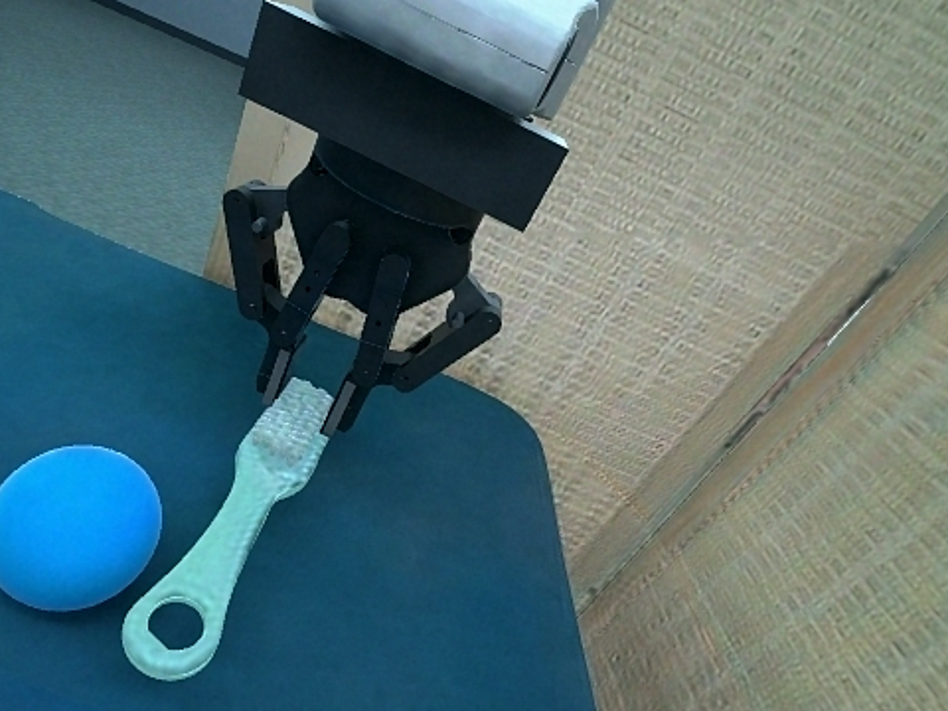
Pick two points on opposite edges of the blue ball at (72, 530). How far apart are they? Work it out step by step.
Actual size ≈ 5.9 cm
Edges: (72, 446), (72, 610)
Size in pixels = 610 - 446 = 164 px
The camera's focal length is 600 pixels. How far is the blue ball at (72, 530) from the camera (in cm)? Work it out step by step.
Depth = focal length · actual size / size in pixels = 600 · 5.9 / 164 = 21.6 cm
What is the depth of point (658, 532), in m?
0.592
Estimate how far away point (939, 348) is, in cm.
42.1
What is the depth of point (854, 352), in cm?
46.4
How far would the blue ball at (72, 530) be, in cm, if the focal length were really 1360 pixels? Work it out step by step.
Depth = focal length · actual size / size in pixels = 1360 · 5.9 / 164 = 48.9 cm
